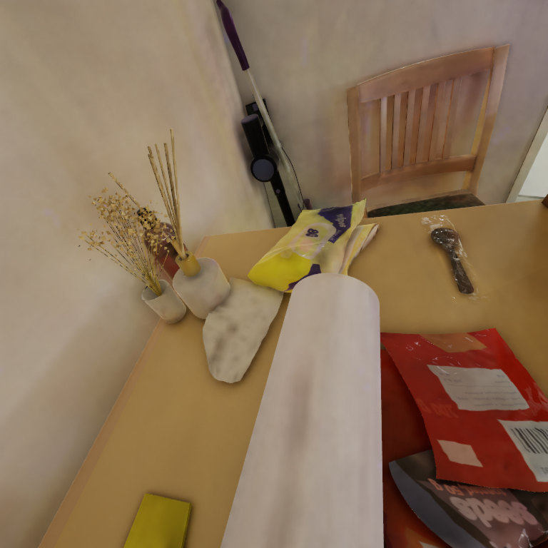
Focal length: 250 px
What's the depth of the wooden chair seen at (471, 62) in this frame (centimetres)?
79.7
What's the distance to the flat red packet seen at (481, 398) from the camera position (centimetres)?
21.7
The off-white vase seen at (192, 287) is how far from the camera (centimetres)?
37.0
